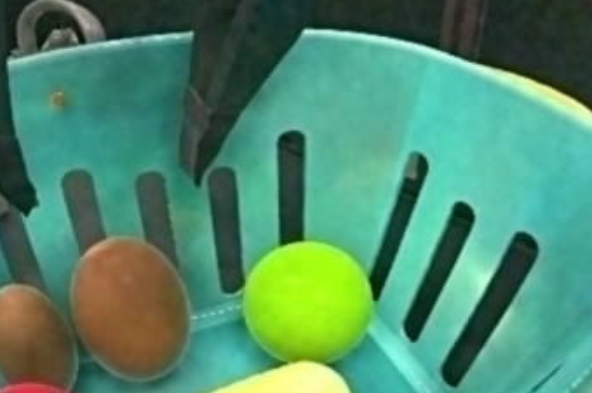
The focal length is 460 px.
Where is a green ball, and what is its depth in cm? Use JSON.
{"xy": [319, 310], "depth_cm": 16.9}
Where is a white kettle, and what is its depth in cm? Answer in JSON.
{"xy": [30, 44], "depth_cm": 35.2}
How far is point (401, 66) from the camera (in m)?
0.19
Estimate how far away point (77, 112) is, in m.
0.16
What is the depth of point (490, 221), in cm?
16.5
